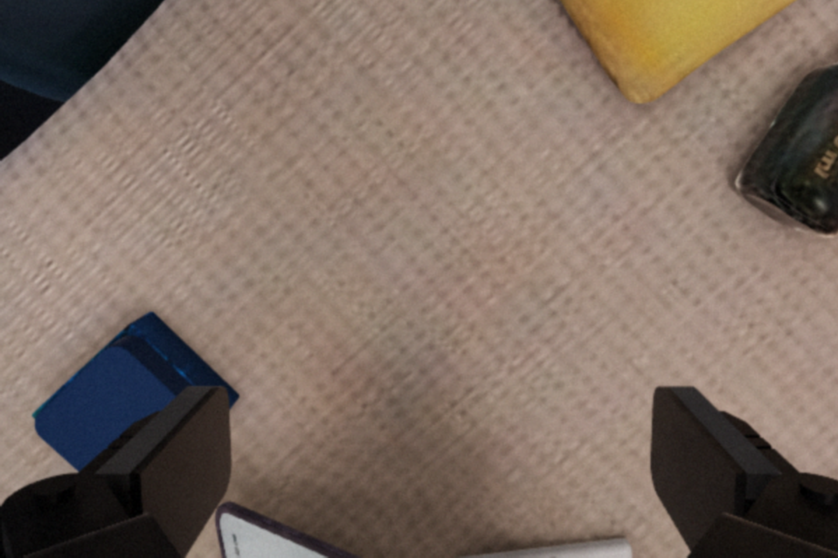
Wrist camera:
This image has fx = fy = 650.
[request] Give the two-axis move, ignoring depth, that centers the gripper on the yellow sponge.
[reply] right: 11.2 centimetres, then up: 11.8 centimetres
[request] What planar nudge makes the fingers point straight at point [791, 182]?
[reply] right: 15.9 centimetres, then up: 4.0 centimetres
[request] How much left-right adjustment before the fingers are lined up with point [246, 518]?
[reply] left: 8.8 centimetres
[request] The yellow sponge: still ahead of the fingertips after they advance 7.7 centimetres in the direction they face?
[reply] yes
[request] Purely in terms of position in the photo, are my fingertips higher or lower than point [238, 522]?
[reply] higher
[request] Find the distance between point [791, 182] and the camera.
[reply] 29.8 centimetres
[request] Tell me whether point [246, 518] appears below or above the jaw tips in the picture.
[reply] below
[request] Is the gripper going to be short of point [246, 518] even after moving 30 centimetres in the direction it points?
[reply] no
